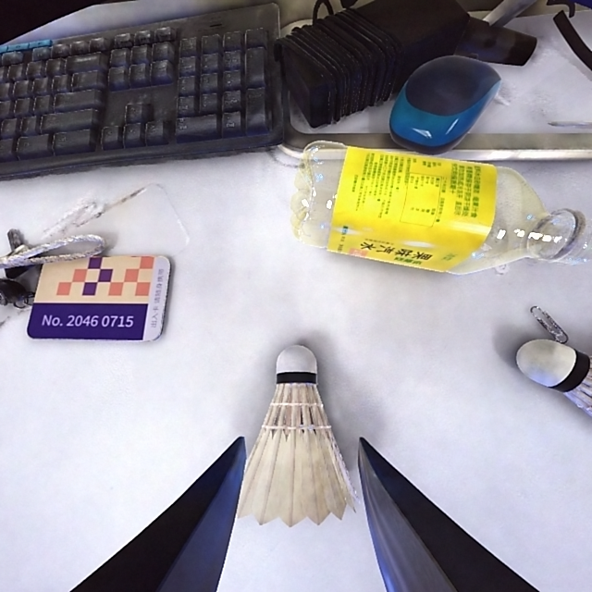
What's the camera depth reading for the spot at pixel x=26, y=88? Answer in a sentence. The distance between the lens and the spot at pixel x=26, y=88 is 213 millimeters.
Length of the straight line joining the mouse at x=437, y=117 and the checkered card at x=80, y=306? Answer in a sentence. The vector from the mouse at x=437, y=117 to the checkered card at x=80, y=306 has a length of 288 millimeters.
depth of the spot at pixel x=48, y=166 relative to the clear plastic bottle at x=389, y=210, how much more
Answer in a sentence. The additional distance from the camera to the spot at pixel x=48, y=166, beyond the clear plastic bottle at x=389, y=210, is 73 millimeters.
Identify the one closer to the camera: the badminton shuttlecock at x=302, y=461 or the black keyboard at x=113, y=88. Answer in a sentence. For the badminton shuttlecock at x=302, y=461 versus the black keyboard at x=113, y=88, closer to the camera is the badminton shuttlecock.
